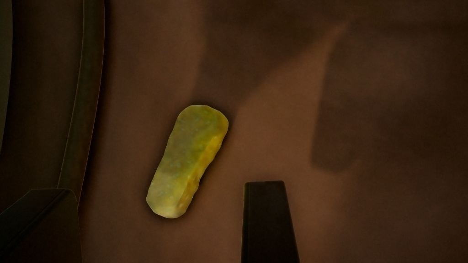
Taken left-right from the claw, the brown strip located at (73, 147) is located 28 millimeters left.
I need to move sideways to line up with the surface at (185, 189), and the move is 1 millimeter right.
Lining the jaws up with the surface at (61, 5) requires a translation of 38 millimeters left and 44 millimeters up.
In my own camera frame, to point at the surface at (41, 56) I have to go up.
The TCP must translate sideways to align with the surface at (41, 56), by 43 millimeters left.
